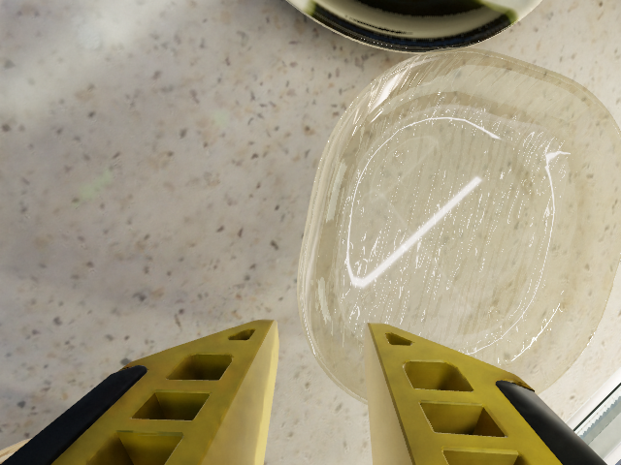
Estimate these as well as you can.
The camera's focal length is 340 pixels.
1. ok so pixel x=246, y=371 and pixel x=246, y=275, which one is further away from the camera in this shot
Pixel x=246, y=275
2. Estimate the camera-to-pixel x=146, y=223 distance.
About 124mm
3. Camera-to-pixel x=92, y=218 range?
About 120mm
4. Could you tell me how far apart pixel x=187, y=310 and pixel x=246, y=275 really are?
About 27mm
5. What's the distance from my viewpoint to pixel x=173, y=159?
About 122mm
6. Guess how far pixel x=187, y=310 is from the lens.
About 132mm
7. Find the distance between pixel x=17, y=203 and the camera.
About 114mm
